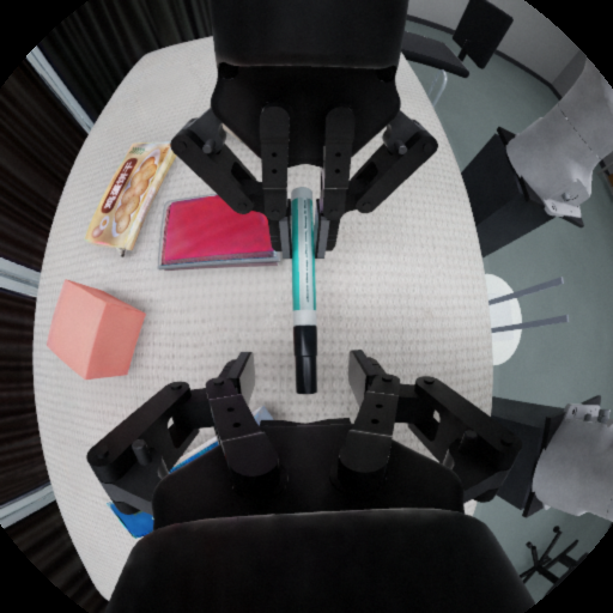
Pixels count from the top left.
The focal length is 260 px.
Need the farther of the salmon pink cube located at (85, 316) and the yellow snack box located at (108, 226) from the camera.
The yellow snack box

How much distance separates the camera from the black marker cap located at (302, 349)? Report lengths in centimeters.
16.1 cm

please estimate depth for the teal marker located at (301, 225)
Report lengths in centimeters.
17.3 cm

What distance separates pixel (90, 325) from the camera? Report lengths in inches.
6.4 in

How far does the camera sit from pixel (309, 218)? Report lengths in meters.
0.176 m

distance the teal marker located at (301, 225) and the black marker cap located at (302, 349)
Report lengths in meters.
0.084 m

